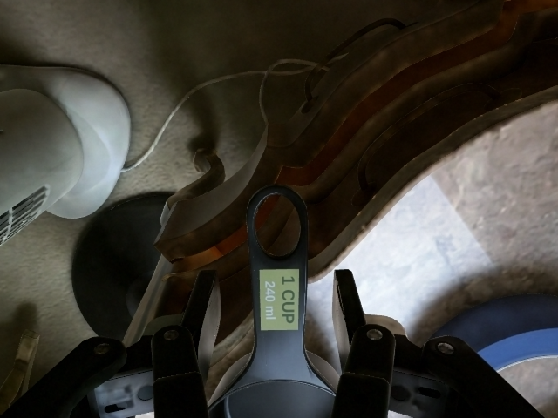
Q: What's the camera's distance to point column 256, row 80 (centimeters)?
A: 71.5 centimeters
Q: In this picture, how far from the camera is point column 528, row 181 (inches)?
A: 7.7 inches
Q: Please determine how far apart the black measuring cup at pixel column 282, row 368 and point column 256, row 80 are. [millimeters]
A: 591 millimeters
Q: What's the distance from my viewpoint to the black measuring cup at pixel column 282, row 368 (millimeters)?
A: 187 millimeters
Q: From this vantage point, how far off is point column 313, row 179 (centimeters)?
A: 42.3 centimeters
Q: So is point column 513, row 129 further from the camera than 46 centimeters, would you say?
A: No
